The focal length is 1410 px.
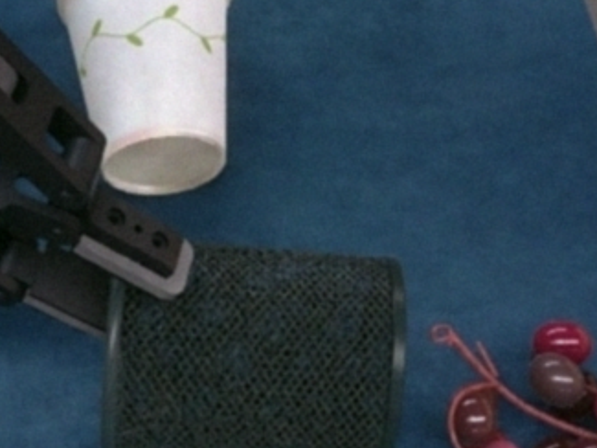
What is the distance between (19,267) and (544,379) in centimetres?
19.3

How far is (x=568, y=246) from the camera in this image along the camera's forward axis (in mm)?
596

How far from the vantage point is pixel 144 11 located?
56.5 cm

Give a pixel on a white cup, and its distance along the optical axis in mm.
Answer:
(129,50), 561 mm

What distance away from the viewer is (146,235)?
0.44 metres

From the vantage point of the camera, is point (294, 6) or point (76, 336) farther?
point (294, 6)

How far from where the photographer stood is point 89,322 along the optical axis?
466mm

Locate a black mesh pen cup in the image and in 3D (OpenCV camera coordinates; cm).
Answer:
(392, 333), at (3.2, 3.7, 47.4)

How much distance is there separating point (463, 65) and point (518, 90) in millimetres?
28

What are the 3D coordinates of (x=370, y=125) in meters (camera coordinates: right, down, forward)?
(0.031, -0.043, 0.623)

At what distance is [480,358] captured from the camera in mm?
563

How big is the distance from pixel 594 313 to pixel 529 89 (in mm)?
117

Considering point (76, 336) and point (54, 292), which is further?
point (76, 336)

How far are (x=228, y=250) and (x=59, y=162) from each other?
123mm

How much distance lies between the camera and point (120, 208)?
1.441 ft

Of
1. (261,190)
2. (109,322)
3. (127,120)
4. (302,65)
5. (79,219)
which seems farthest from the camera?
(302,65)

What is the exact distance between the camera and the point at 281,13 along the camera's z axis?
65.4 centimetres

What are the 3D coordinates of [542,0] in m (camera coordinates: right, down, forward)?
(0.115, -0.105, 0.671)

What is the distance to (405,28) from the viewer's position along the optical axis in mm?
655
